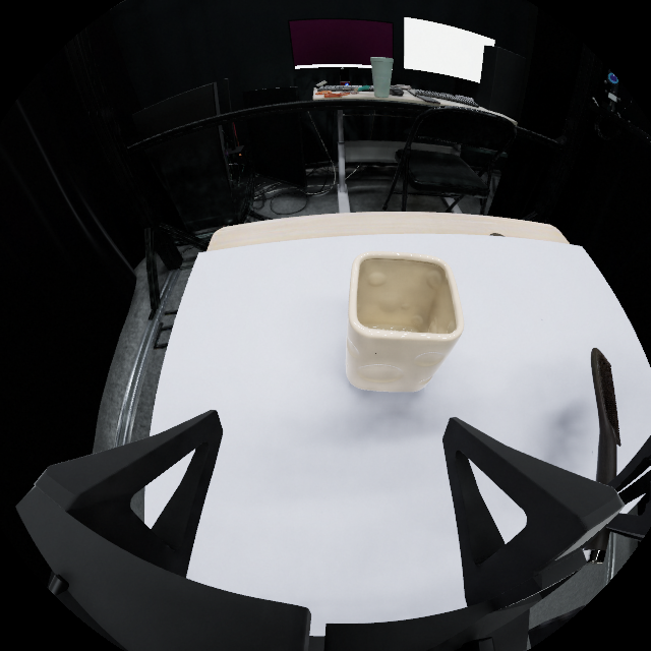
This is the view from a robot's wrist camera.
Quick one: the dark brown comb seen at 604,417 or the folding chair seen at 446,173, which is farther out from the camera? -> The folding chair lies farther out.
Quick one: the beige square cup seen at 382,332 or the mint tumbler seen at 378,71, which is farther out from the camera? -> The mint tumbler lies farther out.
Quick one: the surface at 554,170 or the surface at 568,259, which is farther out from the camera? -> The surface at 554,170 lies farther out.
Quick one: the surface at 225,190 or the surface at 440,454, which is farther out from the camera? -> The surface at 225,190 lies farther out.
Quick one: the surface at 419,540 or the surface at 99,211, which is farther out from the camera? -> The surface at 99,211 lies farther out.
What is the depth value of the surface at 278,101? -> That's 1222mm.
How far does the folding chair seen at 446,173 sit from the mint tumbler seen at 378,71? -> ~540mm
